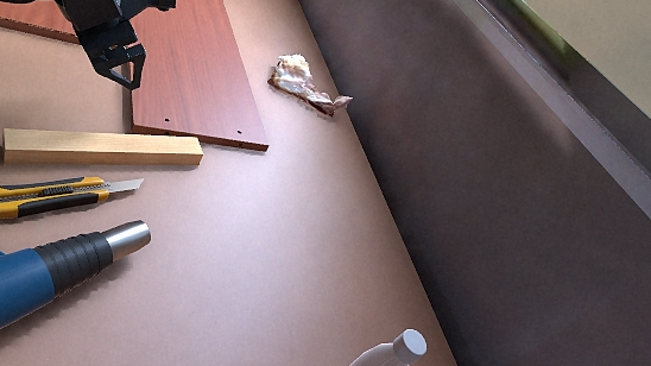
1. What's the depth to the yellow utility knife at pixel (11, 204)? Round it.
0.55m.
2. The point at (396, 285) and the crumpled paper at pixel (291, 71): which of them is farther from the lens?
The crumpled paper at pixel (291, 71).
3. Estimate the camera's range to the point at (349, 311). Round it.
0.70m.
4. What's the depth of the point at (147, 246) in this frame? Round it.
0.62m.
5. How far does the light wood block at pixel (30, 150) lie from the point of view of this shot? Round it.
0.60m.
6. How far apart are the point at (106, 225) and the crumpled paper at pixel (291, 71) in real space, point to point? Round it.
0.55m.
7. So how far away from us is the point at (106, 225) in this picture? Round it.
0.61m.
